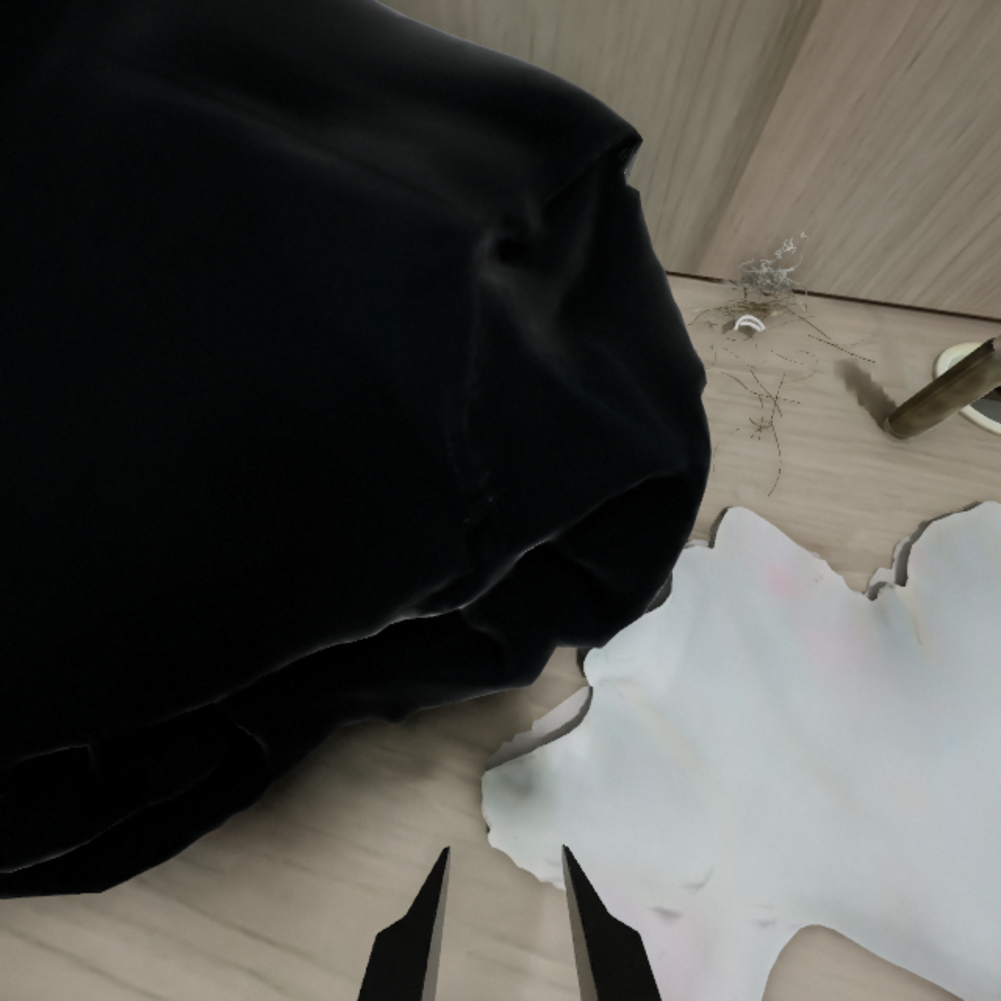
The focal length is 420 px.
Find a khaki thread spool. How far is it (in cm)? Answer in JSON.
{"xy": [911, 418], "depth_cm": 21.9}
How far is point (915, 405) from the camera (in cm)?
21.5
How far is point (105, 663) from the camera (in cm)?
12.6
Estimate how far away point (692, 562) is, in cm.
19.6
